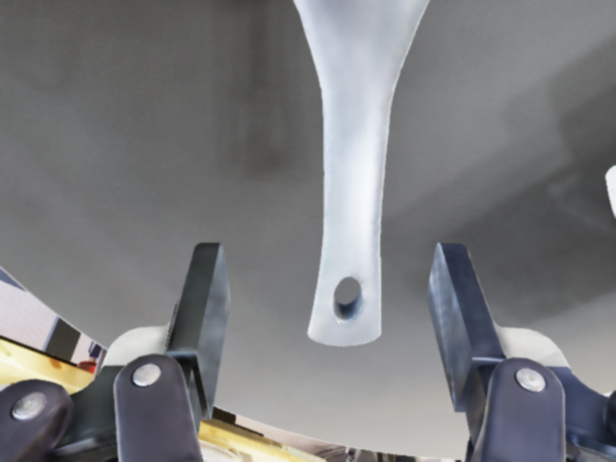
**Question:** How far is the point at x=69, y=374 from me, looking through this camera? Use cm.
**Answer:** Roughly 55.3 cm.

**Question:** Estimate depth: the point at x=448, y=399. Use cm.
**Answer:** Approximately 49.9 cm.

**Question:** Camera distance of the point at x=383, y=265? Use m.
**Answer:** Roughly 0.333 m from the viewpoint.

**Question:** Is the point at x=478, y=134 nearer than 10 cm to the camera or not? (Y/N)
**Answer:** N

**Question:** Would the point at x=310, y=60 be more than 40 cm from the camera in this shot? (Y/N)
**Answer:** N

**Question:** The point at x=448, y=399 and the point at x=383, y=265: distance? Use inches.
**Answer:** Looks like 9.7 in.

